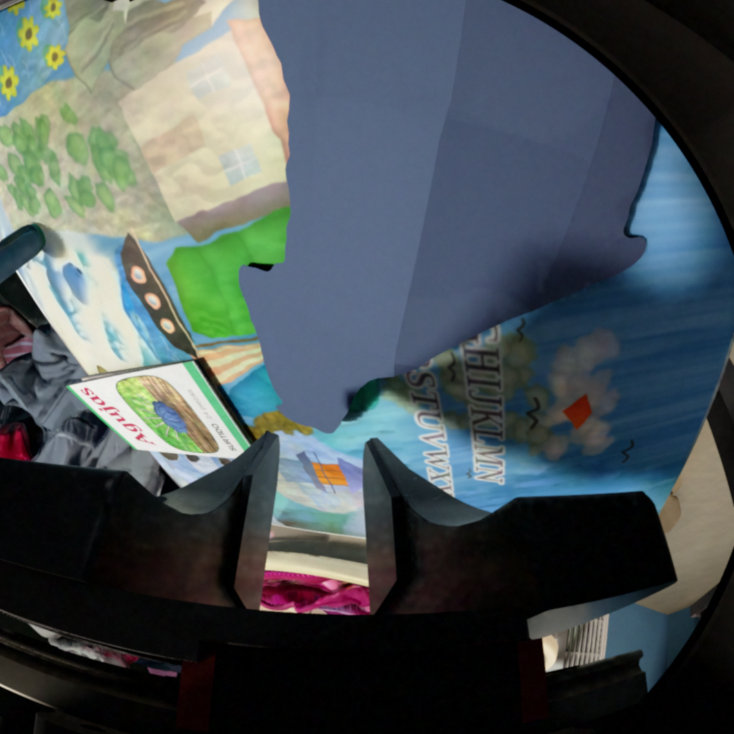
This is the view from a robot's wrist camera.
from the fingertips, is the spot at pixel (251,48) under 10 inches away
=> yes
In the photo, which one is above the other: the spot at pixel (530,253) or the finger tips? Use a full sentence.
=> The spot at pixel (530,253) appears above the finger tips in the photo.
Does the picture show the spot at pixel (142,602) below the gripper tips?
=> Yes.
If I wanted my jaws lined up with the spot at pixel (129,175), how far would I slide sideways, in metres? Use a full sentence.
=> With respect to the gripper tips, the lateral displacement of the spot at pixel (129,175) is 0.088 metres left.
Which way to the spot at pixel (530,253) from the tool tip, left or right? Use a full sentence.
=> To line up with the spot at pixel (530,253), the gripper must shift right.
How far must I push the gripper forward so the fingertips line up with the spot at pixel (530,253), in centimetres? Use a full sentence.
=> Along where the gripper points, the separation between its tips and the spot at pixel (530,253) is 1.4 centimetres.
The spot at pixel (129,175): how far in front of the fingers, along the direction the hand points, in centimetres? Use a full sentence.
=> Counting only the direction the gripper points, the spot at pixel (129,175) is ahead of the jaw tips by 8.5 centimetres.
